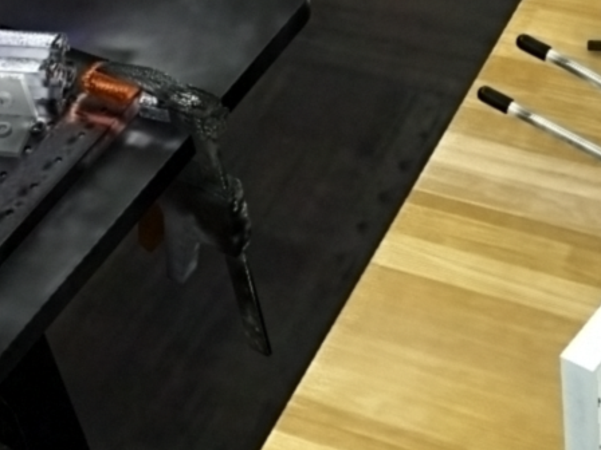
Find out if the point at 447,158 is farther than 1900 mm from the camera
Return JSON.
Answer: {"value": false}
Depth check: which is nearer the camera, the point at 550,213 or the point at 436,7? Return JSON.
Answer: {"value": "point at 550,213"}
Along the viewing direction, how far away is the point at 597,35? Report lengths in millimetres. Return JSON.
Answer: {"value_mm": 1183}
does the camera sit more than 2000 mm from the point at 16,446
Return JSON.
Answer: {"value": false}
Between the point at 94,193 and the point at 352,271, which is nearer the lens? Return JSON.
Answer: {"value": "point at 94,193"}
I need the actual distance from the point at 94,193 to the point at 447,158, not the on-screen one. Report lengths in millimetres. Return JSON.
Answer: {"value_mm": 230}
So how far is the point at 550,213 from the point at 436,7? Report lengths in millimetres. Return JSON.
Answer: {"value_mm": 1306}
